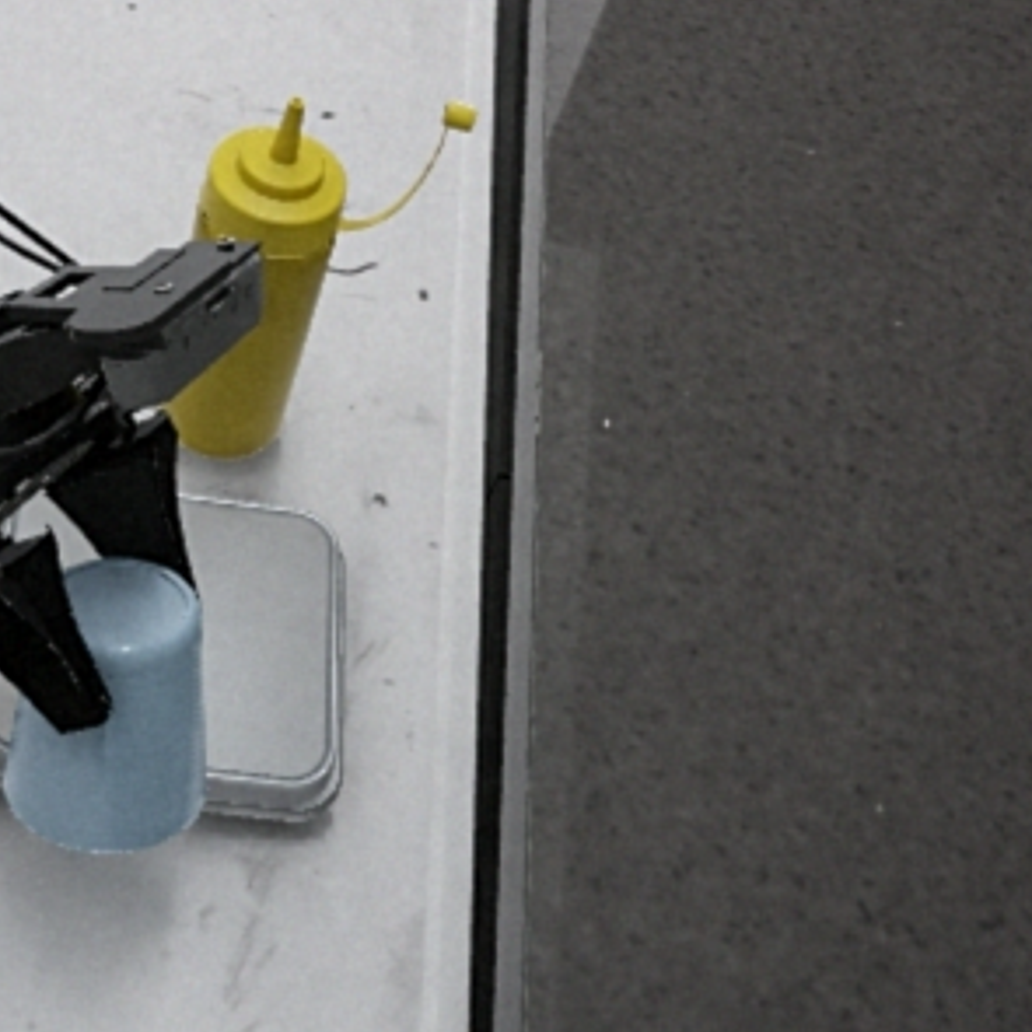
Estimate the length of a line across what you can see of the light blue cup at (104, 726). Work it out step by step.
Physical span: about 10.2 cm
Edges: (104, 559), (104, 852)
Span in the image = 852 - 559 = 293 px
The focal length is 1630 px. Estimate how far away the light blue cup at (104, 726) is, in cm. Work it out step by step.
Depth = focal length * physical span / span in the image = 1630 * 10.2 / 293 = 56.7 cm
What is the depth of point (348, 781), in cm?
69.9
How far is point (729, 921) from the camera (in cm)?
58.6
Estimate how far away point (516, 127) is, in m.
1.034
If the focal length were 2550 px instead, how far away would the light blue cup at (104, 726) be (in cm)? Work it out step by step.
Depth = focal length * physical span / span in the image = 2550 * 10.2 / 293 = 88.8 cm
